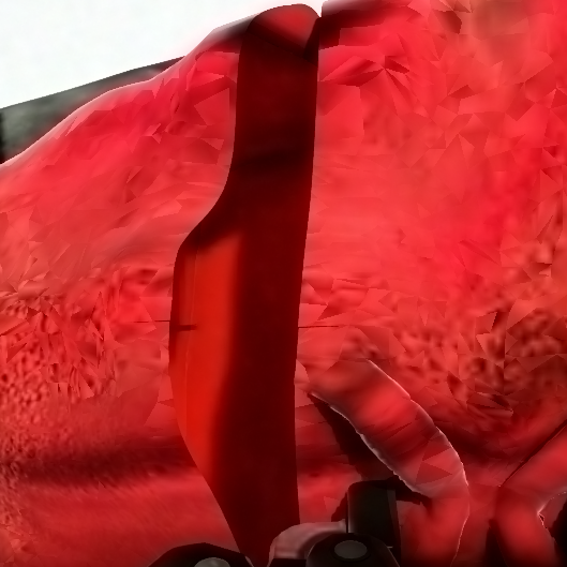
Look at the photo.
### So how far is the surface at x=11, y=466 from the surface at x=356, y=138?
It's about 3.5 inches.

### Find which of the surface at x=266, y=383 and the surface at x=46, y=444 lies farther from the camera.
It would be the surface at x=266, y=383.

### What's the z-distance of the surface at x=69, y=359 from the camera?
It's roughly 6.2 inches from the lens.

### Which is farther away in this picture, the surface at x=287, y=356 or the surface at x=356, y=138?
I think the surface at x=287, y=356.

